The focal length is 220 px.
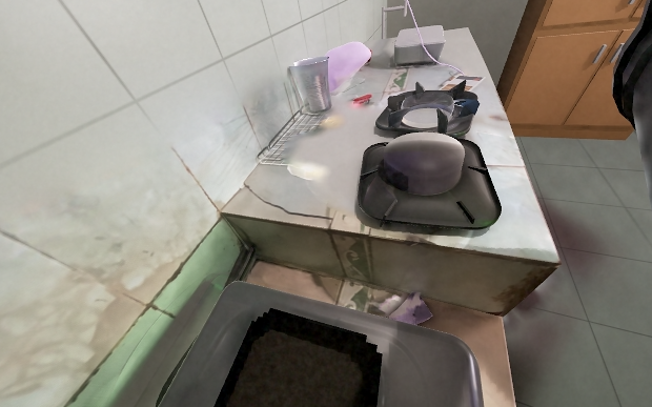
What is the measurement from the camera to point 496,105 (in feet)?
1.852

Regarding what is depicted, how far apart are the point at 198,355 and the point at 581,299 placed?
157.7cm

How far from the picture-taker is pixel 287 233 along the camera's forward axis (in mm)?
465

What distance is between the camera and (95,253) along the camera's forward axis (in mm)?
301

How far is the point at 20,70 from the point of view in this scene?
22.9cm

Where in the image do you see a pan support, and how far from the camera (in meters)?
(460, 195), 0.345 meters

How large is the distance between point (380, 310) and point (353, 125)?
48.6 centimetres

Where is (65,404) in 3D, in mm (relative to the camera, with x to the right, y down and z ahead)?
(-336, 260, 291)

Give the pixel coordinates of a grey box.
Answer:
(405, 53)

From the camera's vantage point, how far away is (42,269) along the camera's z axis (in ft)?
0.849

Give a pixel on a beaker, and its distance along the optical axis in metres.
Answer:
(306, 75), 0.665 metres

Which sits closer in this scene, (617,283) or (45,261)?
(45,261)

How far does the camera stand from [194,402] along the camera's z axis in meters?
0.285

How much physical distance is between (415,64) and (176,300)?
3.612 feet

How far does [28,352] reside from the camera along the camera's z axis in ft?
0.842

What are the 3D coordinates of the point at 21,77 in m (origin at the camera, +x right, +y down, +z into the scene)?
(-0.307, -0.127, 0.230)

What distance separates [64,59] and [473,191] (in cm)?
55.5

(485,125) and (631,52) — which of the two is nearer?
(631,52)

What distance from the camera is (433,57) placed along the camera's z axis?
845mm

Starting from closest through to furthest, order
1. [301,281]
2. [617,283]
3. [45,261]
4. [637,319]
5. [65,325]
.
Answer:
1. [45,261]
2. [65,325]
3. [301,281]
4. [637,319]
5. [617,283]
